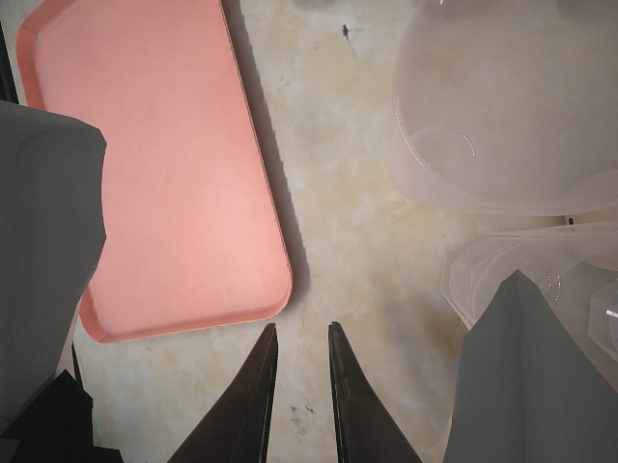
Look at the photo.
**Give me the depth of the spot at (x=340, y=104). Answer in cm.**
16.0 cm

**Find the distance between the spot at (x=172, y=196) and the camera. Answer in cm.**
20.3 cm

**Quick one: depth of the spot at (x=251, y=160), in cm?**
17.8 cm

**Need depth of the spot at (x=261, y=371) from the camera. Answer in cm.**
7.4 cm

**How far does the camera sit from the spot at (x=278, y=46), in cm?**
17.0 cm

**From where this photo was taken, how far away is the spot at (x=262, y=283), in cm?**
18.2 cm

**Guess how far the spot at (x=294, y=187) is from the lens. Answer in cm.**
17.3 cm

